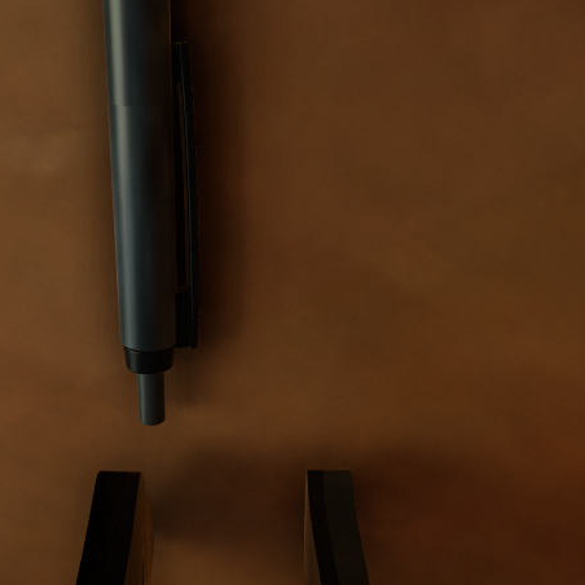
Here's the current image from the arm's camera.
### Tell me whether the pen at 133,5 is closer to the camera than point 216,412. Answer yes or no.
Yes

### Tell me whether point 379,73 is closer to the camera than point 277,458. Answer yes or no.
Yes

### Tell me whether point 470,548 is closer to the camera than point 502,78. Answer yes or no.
No

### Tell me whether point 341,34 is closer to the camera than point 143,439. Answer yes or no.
Yes

